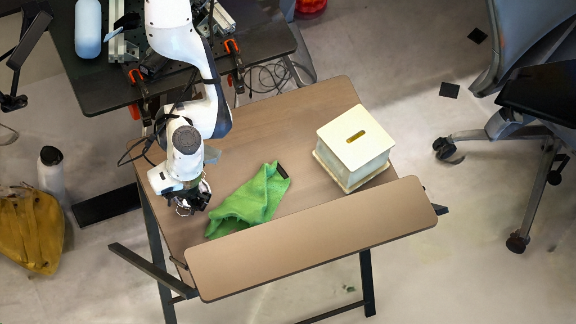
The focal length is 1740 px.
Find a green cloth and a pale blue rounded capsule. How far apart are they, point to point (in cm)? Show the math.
Green cloth: pixel (272, 181), depth ≈ 446.7 cm
Pale blue rounded capsule: pixel (87, 25), depth ≈ 447.9 cm
Offset in the image plane ≈ 62.3 cm
Depth offset = 447.9 − 446.7 = 1.2 cm
Straight-line distance = √(offset in the image plane² + depth offset²) = √(62.3² + 1.2²) = 62.3 cm
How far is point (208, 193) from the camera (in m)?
4.28
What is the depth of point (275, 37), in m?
4.62
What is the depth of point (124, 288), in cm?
505.6
